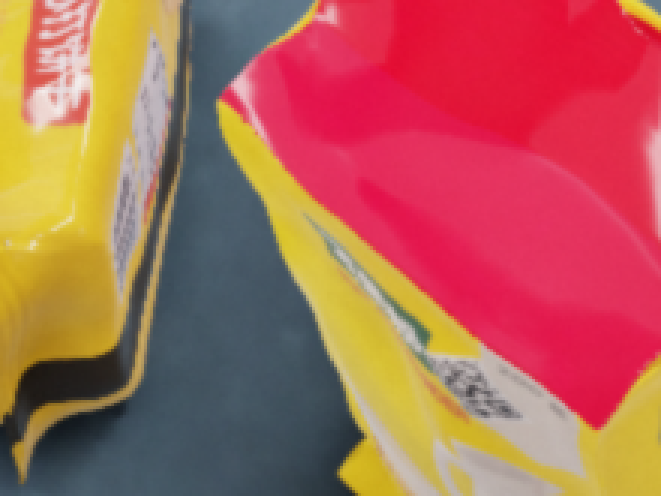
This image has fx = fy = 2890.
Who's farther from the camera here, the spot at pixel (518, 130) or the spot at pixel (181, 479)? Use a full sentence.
Comparing the spot at pixel (181, 479) and the spot at pixel (518, 130), the more distant object is the spot at pixel (181, 479).
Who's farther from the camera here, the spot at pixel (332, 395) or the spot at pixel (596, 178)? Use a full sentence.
Comparing the spot at pixel (596, 178) and the spot at pixel (332, 395), the more distant object is the spot at pixel (332, 395).
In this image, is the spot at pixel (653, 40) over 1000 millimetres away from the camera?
nope
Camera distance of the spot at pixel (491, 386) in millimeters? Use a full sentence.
The picture puts the spot at pixel (491, 386) at a depth of 505 millimetres.
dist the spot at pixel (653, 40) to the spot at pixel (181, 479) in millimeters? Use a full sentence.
The spot at pixel (653, 40) and the spot at pixel (181, 479) are 188 millimetres apart.
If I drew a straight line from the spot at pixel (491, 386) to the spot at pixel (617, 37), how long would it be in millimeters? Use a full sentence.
The segment joining the spot at pixel (491, 386) and the spot at pixel (617, 37) has a length of 65 millimetres.
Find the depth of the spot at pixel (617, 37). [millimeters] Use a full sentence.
The camera sees the spot at pixel (617, 37) at a depth of 510 millimetres.
